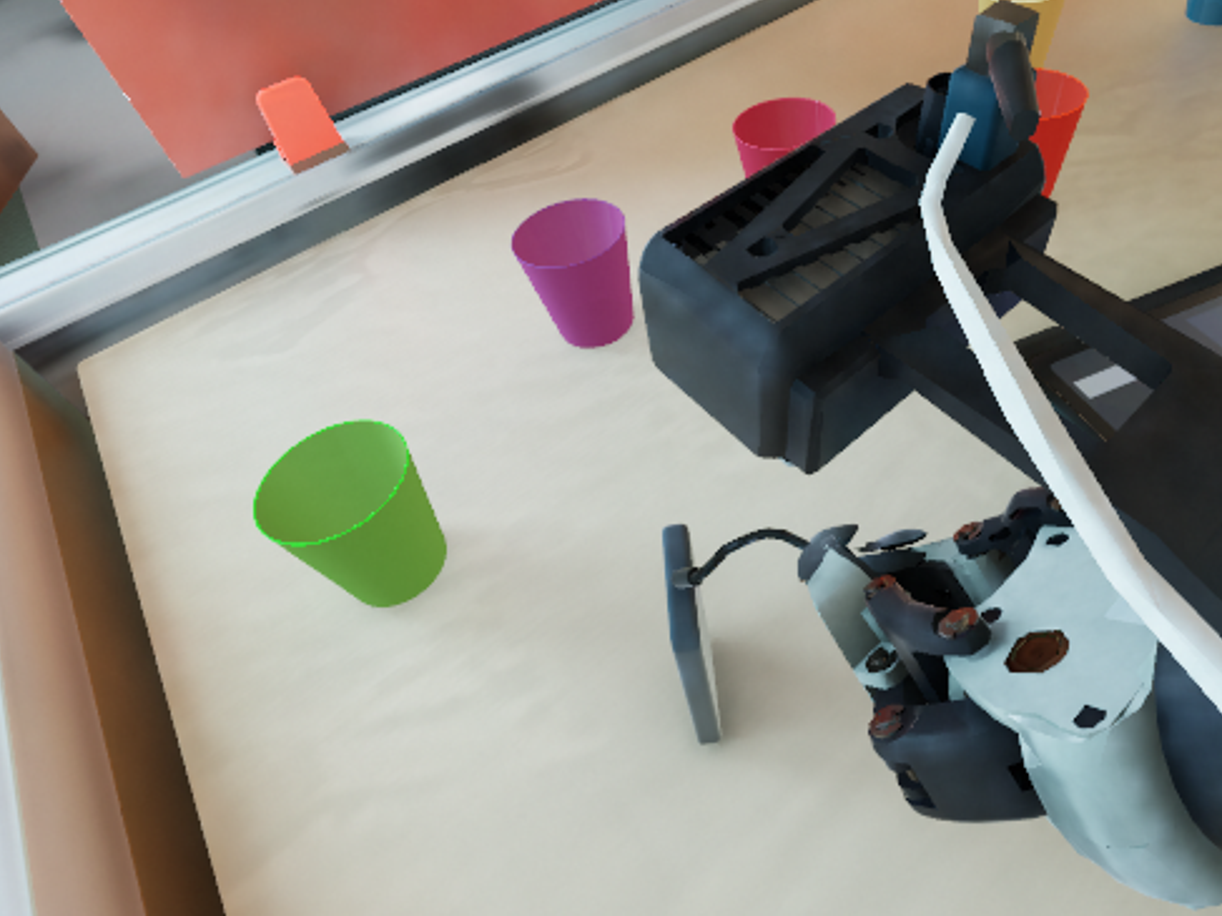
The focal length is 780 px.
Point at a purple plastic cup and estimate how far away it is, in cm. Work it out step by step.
Position in the image: (598, 292)
Opposite edges: (565, 200), (579, 348)
Span in pixels = √((579 − 565)² + (348 − 200)²) = 149 px
Real span ≈ 10.6 cm
Distance from the camera = focal length × real span ÷ span in pixels = 780 × 10.6 ÷ 149 = 55.5 cm
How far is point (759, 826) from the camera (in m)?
0.337
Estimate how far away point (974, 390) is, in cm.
10.6
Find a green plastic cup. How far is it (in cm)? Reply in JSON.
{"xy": [355, 535], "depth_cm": 37.7}
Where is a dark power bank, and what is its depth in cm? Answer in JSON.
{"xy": [678, 621], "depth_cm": 29.0}
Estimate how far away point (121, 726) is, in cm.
43.3
